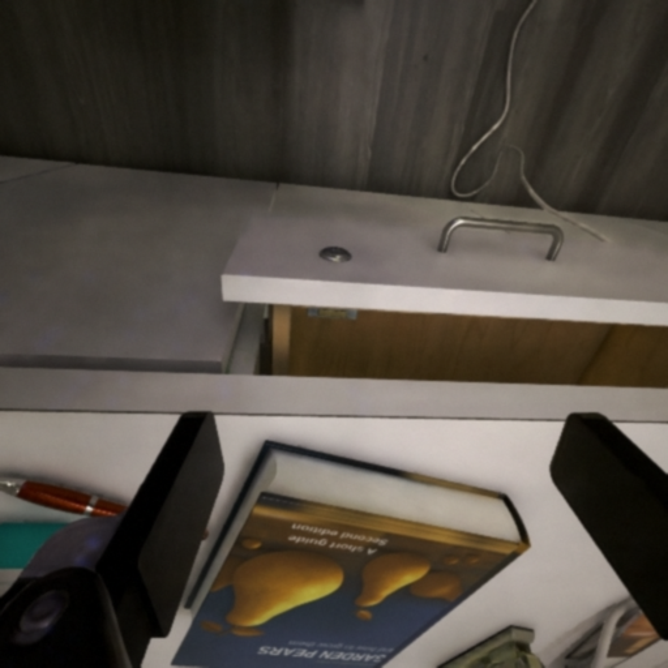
1. Compute the depth of the red pen seen at column 73, row 502 in camera coordinates.
22.9 cm.
2. what is distance of the surface at column 20, row 137 to the camera
85.5 cm.
3. Of the surface at column 317, row 68 and the hardcover book seen at column 365, row 535, which one is farther from the camera?
The surface at column 317, row 68.
